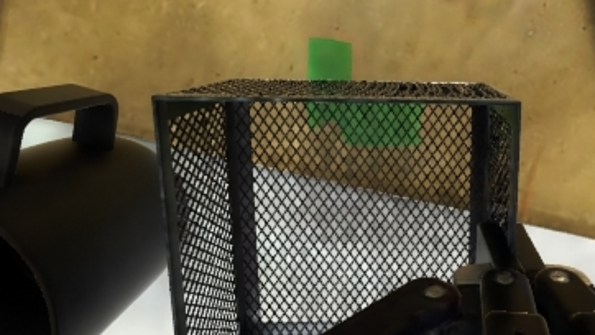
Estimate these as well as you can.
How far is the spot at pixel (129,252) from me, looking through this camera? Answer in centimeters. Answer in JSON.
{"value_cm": 21.4}
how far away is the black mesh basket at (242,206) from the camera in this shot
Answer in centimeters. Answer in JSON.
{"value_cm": 21.0}
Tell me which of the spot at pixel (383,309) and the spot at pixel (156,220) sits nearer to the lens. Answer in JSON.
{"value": "spot at pixel (383,309)"}
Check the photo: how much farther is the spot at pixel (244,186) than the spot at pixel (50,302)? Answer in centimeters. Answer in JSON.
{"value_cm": 3.3}
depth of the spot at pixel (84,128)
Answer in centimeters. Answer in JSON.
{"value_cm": 23.8}
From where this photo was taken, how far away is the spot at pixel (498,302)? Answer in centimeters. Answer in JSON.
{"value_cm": 10.4}
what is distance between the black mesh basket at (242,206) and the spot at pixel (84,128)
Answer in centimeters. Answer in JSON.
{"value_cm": 7.8}
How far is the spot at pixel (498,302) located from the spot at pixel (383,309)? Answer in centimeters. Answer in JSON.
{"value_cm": 2.6}
